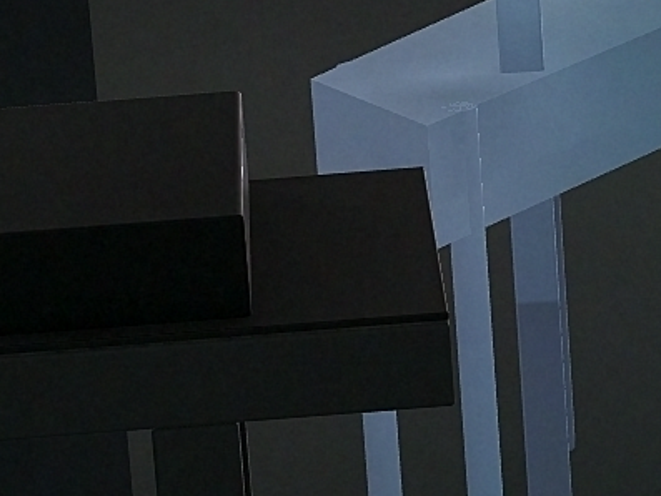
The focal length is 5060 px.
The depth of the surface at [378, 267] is 2.39 metres.
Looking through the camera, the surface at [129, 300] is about 2.33 metres away.
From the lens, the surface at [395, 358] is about 2.32 metres away.
